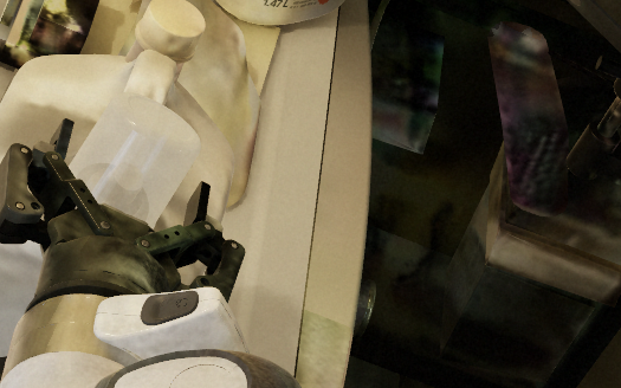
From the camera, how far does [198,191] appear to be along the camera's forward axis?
1364 mm

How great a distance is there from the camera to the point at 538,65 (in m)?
2.55

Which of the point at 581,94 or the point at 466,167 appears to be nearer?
the point at 581,94

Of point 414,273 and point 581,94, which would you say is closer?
point 581,94

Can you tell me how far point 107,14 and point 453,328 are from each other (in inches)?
44.70

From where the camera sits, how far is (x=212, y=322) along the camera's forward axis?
1.18m

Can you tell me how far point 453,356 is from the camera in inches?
114.76

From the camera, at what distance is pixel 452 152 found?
297.1cm

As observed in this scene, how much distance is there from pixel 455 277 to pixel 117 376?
1.87m

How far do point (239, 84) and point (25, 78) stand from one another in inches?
14.89

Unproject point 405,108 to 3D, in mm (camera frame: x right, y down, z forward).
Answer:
(111, -100, 2645)

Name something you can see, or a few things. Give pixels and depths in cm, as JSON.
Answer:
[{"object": "dark box", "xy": [32, 5], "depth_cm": 179.0}]

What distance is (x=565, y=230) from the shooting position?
2.75 m

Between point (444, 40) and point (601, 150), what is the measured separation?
1197mm

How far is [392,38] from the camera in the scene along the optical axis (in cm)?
271.6

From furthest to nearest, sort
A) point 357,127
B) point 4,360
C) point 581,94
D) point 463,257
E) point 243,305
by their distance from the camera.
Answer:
point 463,257
point 581,94
point 357,127
point 243,305
point 4,360

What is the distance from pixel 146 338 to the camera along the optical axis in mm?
1178

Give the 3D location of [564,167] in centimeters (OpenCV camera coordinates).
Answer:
(29.9, -3.1, 265.2)
